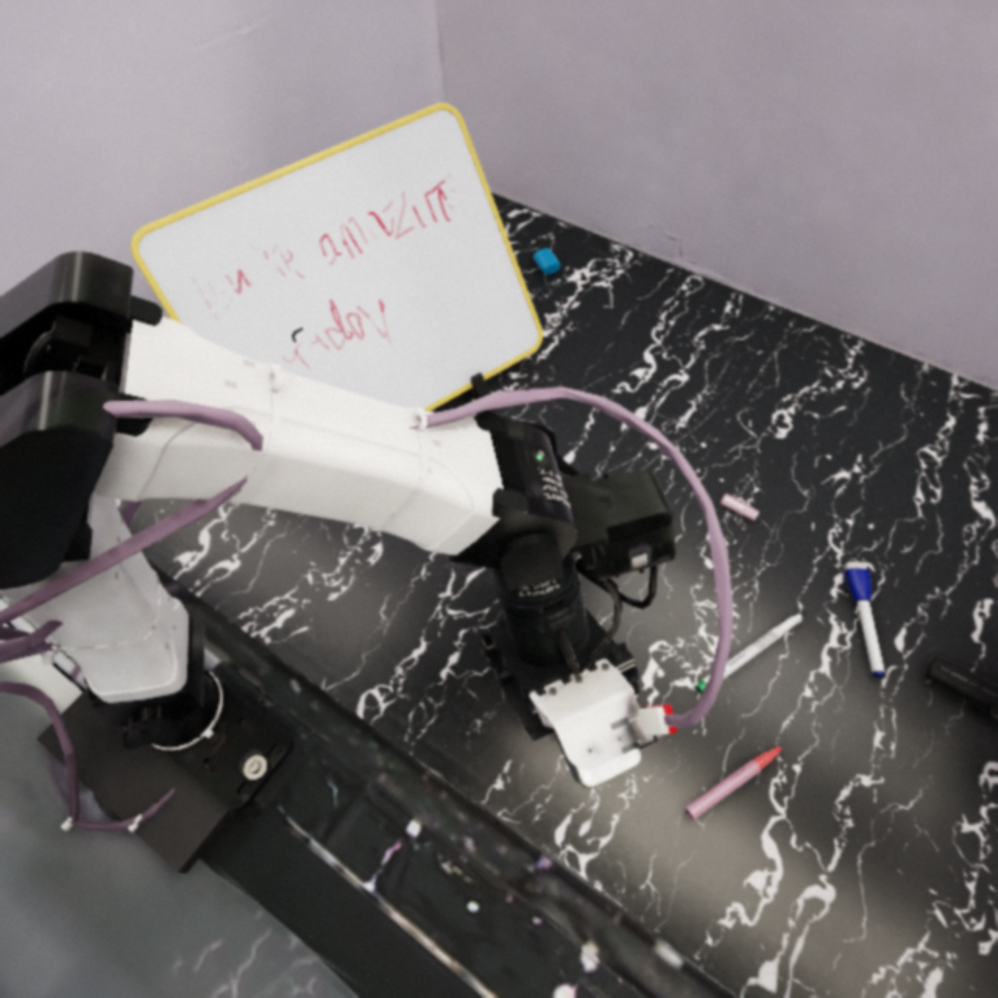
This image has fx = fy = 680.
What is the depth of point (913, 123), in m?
0.644
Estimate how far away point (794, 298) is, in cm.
85.5
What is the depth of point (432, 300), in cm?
73.6
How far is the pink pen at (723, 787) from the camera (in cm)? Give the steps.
Physical size: about 10.0 cm
Edge pixels: (687, 814), (779, 748)
Size in the image = sqrt((779 - 687)^2 + (814 - 748)^2) = 113 px
Depth = focal length * physical size / size in the image = 680 * 10.0 / 113 = 60.2 cm
